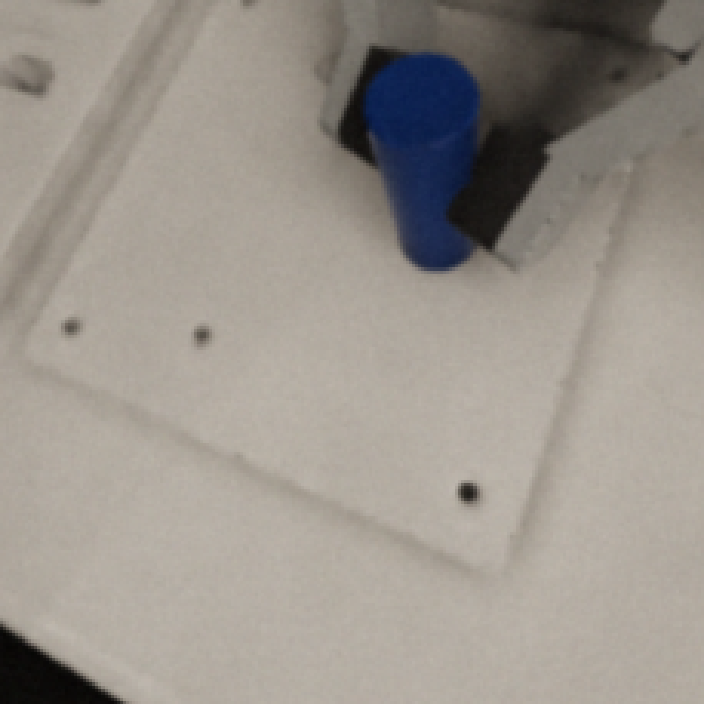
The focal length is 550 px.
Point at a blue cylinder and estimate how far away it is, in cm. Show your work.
Pixel: (431, 112)
Opposite edges: (375, 161), (473, 161)
Size in pixels = 473 - 375 = 98 px
Physical size ~ 1.4 cm
Distance from the camera = focal length * physical size / size in pixels = 550 * 1.4 / 98 = 7.9 cm
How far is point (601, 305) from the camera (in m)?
0.110
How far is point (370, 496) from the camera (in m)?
0.099
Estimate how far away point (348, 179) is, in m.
0.119
